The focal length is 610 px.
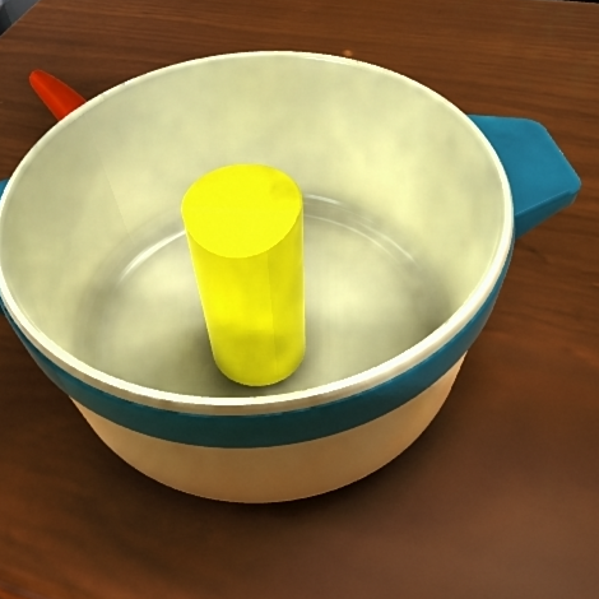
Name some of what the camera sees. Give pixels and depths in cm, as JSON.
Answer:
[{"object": "yellow cylinder", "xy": [249, 300], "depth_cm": 14.3}, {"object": "white pot", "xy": [47, 230], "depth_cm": 16.4}]

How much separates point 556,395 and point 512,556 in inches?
1.92

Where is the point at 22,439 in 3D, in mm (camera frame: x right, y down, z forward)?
(-79, 40, 166)

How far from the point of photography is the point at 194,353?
181mm

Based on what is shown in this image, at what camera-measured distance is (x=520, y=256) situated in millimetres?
206

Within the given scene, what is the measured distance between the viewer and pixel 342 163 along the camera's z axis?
203 millimetres

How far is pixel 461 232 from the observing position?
6.69 inches

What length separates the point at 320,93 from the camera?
0.188m

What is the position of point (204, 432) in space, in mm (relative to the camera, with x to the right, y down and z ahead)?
(-18, 25, 112)

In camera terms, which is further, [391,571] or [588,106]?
[588,106]

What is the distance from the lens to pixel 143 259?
206 mm

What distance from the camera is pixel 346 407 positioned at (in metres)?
0.111

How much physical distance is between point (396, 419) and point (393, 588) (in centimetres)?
4.2

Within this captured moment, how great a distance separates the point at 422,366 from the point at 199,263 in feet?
0.186

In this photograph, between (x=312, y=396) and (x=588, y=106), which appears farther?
(x=588, y=106)

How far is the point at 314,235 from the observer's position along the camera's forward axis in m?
0.212

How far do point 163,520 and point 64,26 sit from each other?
275 millimetres

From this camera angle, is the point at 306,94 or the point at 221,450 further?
the point at 306,94
